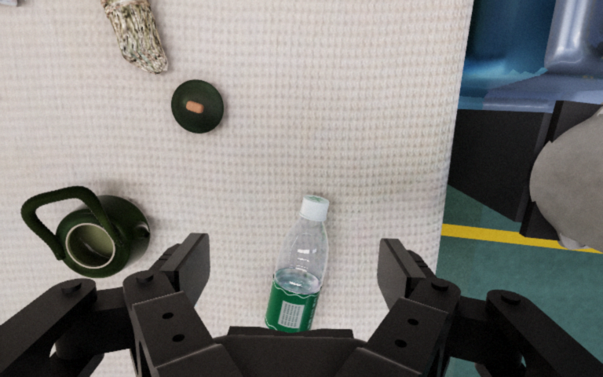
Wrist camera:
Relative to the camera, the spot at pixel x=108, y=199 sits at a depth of 16.3 inches.
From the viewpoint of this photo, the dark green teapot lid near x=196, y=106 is 15.1 inches away.
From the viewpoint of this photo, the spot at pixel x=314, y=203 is 15.4 inches away.
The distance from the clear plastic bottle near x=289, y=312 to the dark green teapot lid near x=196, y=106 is 10.3 inches.
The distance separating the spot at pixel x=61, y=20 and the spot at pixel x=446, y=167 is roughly 19.0 inches.
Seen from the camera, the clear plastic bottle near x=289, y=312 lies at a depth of 16.0 inches.
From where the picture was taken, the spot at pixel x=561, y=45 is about 17.2 inches away.
